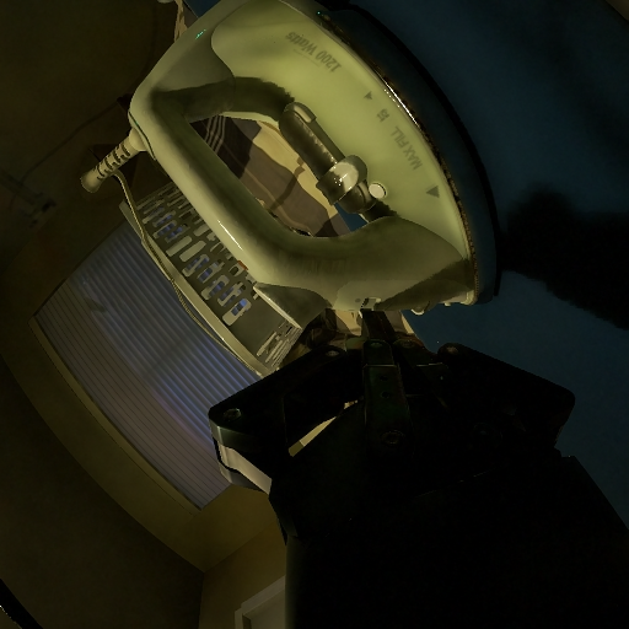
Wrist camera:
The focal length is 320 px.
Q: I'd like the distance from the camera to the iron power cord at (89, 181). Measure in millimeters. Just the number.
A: 145
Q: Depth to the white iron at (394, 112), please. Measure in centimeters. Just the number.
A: 12.4
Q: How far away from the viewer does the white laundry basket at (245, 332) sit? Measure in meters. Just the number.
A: 0.597
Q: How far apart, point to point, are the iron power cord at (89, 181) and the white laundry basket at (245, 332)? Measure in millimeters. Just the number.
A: 466
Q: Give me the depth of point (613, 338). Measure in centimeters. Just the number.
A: 12.7
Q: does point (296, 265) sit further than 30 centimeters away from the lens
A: No
